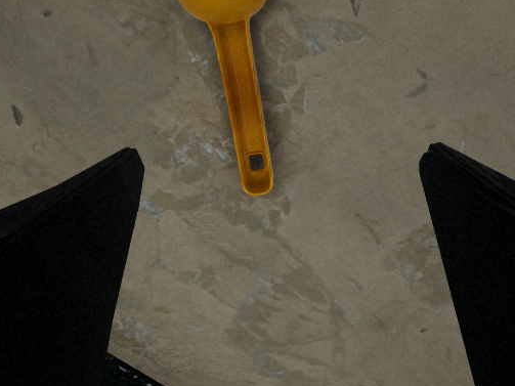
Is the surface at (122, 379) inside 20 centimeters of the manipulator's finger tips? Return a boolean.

false

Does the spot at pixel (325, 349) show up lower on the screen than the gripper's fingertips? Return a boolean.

true

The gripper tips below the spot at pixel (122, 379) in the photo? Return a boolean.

false

